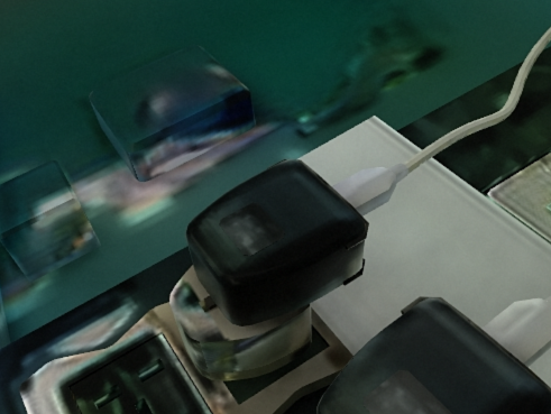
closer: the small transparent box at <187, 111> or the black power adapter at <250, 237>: the black power adapter
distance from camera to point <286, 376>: 0.21 metres
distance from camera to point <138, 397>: 0.20 metres
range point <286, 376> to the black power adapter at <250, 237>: 0.06 metres
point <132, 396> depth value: 0.20 metres
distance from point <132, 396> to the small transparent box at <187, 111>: 0.21 metres
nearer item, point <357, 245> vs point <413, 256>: point <357, 245>
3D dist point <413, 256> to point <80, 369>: 0.14 metres
